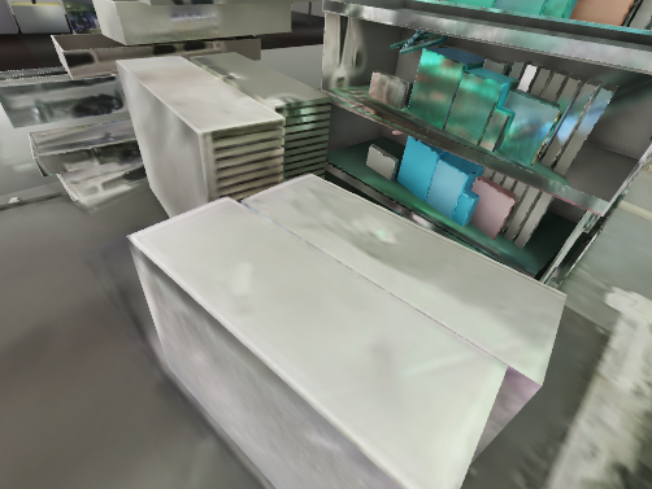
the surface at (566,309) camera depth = 12 inches
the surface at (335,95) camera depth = 11 inches
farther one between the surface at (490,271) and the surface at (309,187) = The surface at (309,187)
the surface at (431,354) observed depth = 5 inches
